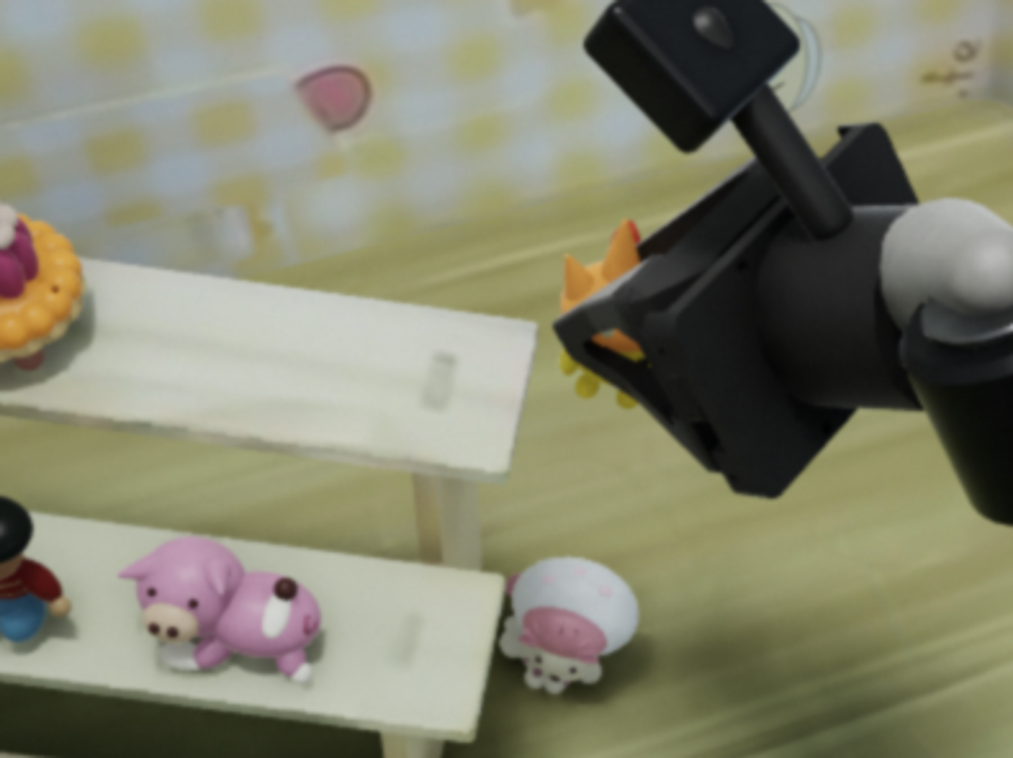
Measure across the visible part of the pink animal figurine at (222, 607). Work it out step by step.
True size ≈ 5.9 cm
Endpoints: (136, 596), (321, 620)
Size in the image = √((321 - 136)² + (620 - 596)²) = 187 px
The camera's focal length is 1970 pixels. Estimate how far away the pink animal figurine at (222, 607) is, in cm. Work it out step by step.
Depth = focal length × true size / size in the image = 1970 × 5.9 / 187 = 62.2 cm
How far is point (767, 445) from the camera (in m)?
0.56
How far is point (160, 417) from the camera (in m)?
0.64
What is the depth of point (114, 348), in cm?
65.3
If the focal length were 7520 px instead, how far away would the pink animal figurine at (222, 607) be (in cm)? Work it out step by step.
Depth = focal length × true size / size in the image = 7520 × 5.9 / 187 = 237.3 cm
